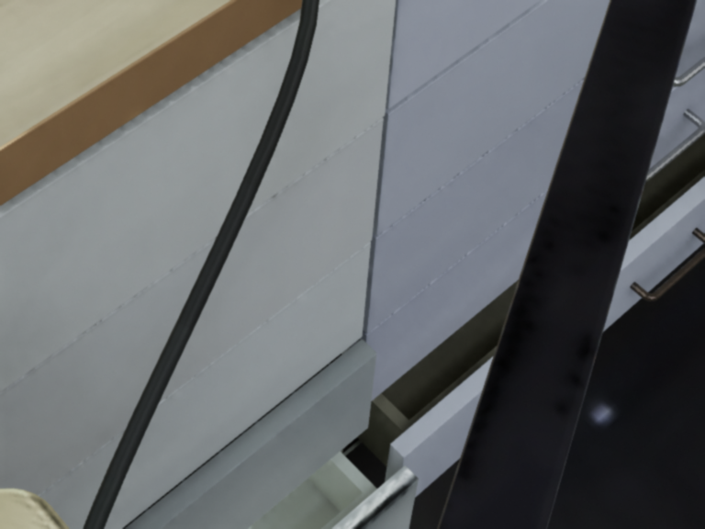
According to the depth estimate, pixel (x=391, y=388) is 1.357 m from the camera.
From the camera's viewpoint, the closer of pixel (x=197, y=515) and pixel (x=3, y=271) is pixel (x=3, y=271).
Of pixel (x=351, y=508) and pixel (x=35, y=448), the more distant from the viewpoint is pixel (x=351, y=508).
